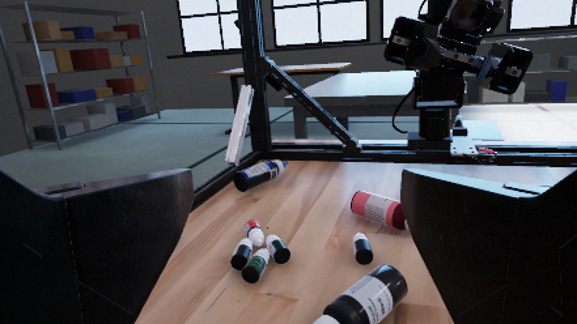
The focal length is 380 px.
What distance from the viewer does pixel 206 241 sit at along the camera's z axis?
1.628 feet

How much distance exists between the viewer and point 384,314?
0.316 metres

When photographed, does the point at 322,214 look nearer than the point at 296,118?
Yes

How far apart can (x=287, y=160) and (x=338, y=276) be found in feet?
1.415

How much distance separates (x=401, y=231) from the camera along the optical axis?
1.560ft

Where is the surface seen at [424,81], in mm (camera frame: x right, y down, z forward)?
(237, -140, 659)

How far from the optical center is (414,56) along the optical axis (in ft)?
1.692

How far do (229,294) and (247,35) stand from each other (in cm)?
52.9

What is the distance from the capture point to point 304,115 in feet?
5.933

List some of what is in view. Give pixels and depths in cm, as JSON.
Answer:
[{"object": "pink food coloring bottle", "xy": [381, 208], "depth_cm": 48.1}, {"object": "small green-labelled bottle", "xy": [259, 264], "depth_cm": 40.1}, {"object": "black food coloring bottle", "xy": [378, 293], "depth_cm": 31.7}, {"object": "blue food coloring bottle", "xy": [249, 179], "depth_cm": 64.0}, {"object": "small dark bottle", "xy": [278, 247], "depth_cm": 42.6}]

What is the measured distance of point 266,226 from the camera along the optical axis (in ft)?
1.709

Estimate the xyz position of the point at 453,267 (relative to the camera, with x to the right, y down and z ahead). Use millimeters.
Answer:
(34, 22, 78)

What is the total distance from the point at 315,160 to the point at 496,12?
41.2cm

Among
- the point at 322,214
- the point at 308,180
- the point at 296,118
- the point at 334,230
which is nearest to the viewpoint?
the point at 334,230

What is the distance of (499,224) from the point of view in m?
0.063

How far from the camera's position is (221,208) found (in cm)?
59.3

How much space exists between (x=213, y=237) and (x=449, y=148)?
45.3 cm

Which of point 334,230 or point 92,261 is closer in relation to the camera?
point 92,261
